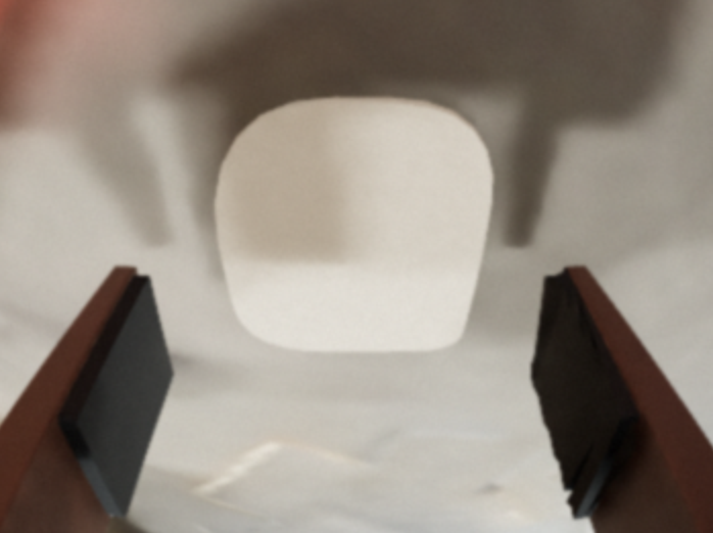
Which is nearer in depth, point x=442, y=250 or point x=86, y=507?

point x=86, y=507

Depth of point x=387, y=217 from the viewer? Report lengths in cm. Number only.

10.9

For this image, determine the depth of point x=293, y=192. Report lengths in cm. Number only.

10.5

